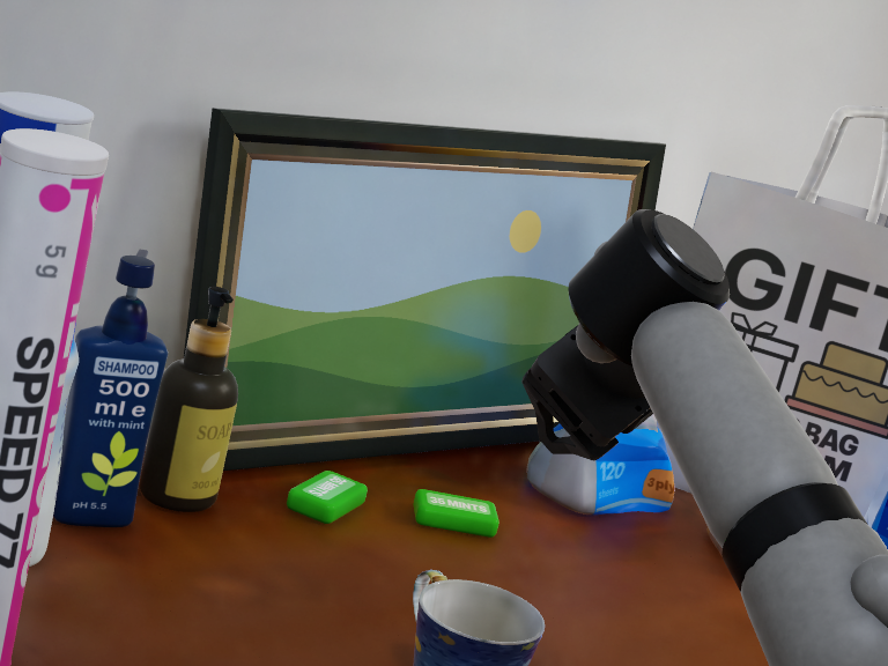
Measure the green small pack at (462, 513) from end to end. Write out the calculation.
Actual size ≈ 8.2 cm
Endpoints: (414, 505), (498, 520)
Size in the image = √((498 − 414)² + (520 − 505)²) = 85 px
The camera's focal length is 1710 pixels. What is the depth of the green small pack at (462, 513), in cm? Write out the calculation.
Distance from the camera = focal length × actual size / size in the image = 1710 × 8.2 / 85 = 165.0 cm
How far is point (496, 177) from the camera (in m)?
1.79
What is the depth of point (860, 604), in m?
0.71
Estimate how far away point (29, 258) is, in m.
1.09
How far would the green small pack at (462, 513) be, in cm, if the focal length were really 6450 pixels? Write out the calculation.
Distance from the camera = focal length × actual size / size in the image = 6450 × 8.2 / 85 = 622.2 cm
